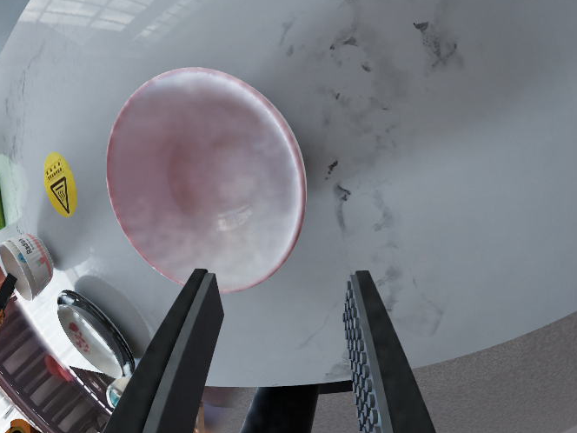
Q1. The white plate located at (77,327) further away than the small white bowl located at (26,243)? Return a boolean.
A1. True

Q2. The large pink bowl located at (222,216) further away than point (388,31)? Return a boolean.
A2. True

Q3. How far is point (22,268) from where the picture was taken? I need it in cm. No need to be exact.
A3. Roughly 31 cm

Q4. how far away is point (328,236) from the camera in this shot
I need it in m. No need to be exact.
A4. Roughly 0.25 m

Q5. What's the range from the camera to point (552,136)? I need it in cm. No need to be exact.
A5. Roughly 16 cm

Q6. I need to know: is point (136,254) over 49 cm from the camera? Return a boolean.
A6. False

